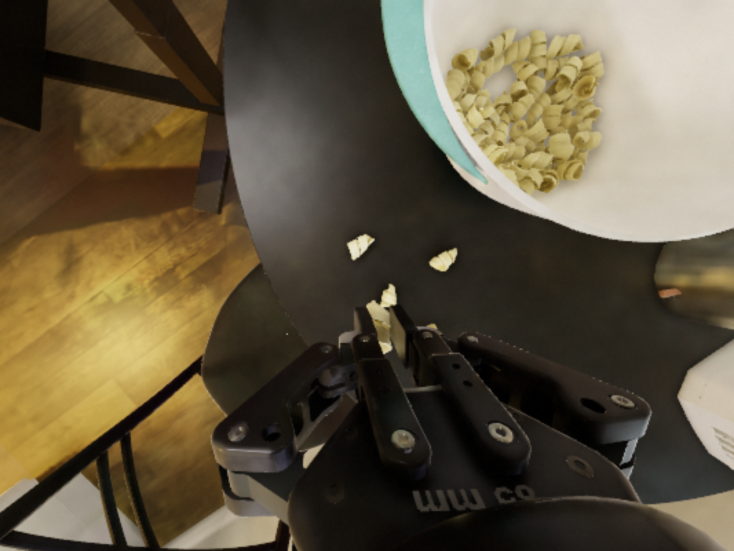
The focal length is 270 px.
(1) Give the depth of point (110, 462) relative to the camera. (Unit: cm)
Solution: ~105.8 centimetres.
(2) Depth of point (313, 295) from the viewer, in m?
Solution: ~0.329 metres.
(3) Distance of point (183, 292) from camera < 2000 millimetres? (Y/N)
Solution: Y.
